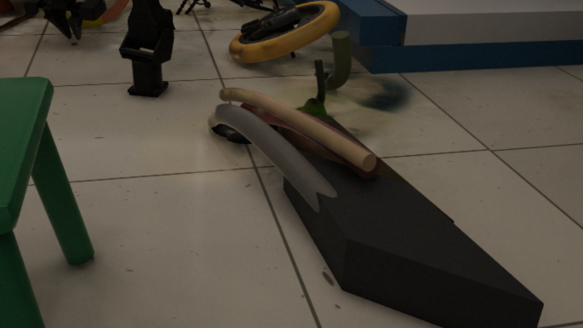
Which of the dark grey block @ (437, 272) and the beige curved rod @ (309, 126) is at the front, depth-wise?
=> That would be the dark grey block.
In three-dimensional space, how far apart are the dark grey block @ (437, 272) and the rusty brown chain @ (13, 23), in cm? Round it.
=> Roughly 139 cm.
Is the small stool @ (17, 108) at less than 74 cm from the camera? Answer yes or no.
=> Yes
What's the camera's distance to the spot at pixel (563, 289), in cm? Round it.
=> I'd say 71 cm.
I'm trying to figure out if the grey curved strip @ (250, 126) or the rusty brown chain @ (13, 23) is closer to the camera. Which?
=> Pretty sure it's the grey curved strip.
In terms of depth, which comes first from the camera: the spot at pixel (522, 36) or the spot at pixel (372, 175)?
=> It's the spot at pixel (372, 175).
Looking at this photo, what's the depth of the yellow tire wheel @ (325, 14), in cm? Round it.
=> The camera is 132 cm from the yellow tire wheel @ (325, 14).
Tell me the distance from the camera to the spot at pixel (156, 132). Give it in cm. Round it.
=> About 104 cm.
